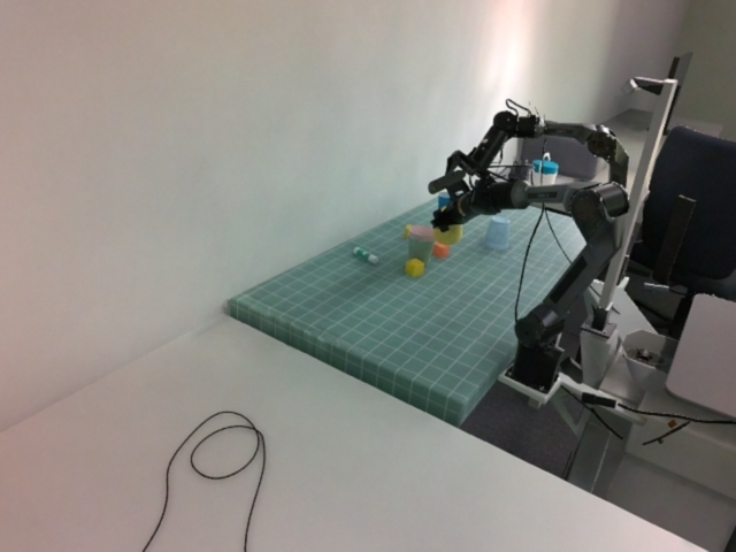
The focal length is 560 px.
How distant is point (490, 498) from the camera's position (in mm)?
913

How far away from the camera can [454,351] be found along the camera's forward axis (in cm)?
121.4

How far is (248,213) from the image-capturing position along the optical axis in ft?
4.269

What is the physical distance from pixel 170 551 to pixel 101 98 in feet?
2.336

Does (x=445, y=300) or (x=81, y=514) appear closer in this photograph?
(x=81, y=514)

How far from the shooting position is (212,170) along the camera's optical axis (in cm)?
116.9

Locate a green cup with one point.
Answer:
(415,248)

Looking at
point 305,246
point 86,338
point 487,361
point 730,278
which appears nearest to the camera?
point 86,338

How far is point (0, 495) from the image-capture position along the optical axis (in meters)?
0.846

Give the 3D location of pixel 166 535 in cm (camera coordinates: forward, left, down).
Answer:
(80.9, 29.1, 37.3)

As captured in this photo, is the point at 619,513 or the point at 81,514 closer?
the point at 81,514

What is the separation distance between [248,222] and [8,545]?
76.3 centimetres

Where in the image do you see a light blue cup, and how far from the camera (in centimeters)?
(499, 223), 167.4 centimeters

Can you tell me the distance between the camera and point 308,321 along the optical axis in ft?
4.168

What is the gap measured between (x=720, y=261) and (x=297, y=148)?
1.826 m

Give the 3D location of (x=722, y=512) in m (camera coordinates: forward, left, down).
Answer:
(1.227, -0.775, 0.516)

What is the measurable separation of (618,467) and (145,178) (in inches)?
47.58

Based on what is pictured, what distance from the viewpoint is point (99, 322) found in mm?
1067

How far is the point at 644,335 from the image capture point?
1.383 meters
